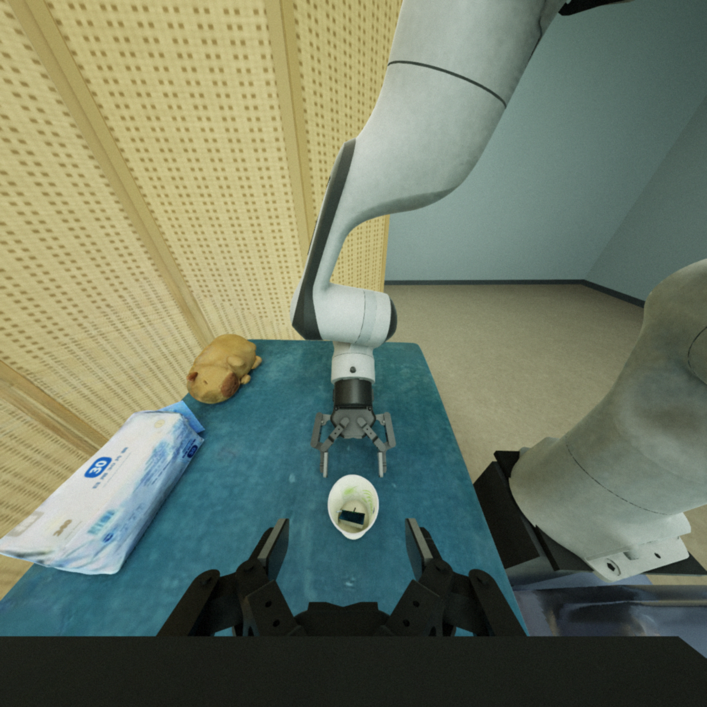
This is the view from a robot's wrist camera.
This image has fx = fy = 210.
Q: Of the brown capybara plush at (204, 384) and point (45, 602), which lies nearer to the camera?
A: Point (45, 602).
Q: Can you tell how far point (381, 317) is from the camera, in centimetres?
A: 32.6 centimetres.
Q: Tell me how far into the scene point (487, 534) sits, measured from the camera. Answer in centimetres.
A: 32.7 centimetres.
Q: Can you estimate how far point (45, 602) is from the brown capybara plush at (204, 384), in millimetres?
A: 339 millimetres.
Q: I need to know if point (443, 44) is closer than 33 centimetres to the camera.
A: Yes.
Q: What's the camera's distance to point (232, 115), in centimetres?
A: 52.1 centimetres.
